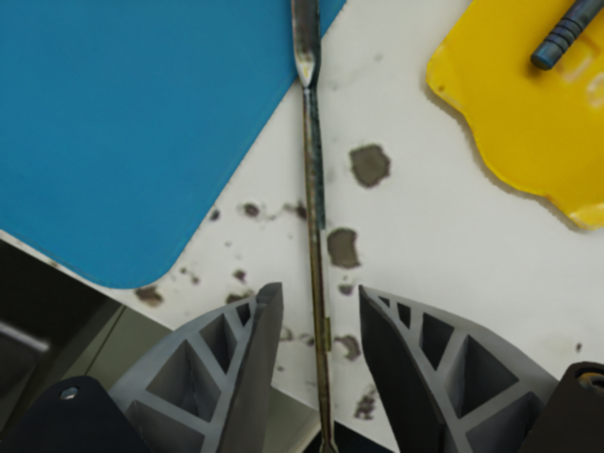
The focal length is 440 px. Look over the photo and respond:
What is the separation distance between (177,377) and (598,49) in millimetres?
128

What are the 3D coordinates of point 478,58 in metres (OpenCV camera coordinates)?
(0.046, -0.044, 0.114)

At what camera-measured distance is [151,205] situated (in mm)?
126

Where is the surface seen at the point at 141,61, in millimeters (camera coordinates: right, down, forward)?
(-42, -43, 114)

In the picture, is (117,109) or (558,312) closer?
(117,109)

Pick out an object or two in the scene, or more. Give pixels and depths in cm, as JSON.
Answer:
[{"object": "small screwdriver", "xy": [549, 44], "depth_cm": 10.8}]

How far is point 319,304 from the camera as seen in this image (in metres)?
0.131

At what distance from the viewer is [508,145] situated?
12.0 cm

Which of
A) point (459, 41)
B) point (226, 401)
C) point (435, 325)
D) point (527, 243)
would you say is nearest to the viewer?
point (226, 401)

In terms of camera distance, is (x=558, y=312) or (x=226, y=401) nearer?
(x=226, y=401)

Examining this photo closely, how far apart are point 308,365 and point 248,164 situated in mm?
69

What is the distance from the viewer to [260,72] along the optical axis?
0.115m

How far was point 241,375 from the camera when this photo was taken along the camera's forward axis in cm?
7.2

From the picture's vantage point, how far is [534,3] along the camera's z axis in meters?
0.110

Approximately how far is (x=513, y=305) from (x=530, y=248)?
0.019 meters

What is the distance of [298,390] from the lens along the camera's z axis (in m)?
0.148

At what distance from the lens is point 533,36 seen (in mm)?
112

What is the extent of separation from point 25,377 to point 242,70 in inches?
13.49
